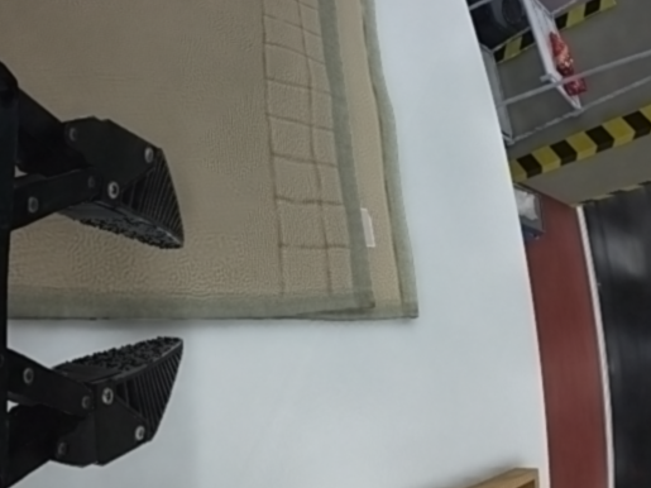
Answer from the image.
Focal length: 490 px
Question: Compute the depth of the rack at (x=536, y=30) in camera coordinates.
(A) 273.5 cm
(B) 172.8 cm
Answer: B

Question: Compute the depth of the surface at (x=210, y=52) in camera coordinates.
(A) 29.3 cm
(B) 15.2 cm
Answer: A

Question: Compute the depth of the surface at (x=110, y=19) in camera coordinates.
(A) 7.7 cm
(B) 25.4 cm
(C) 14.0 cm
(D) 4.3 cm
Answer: B

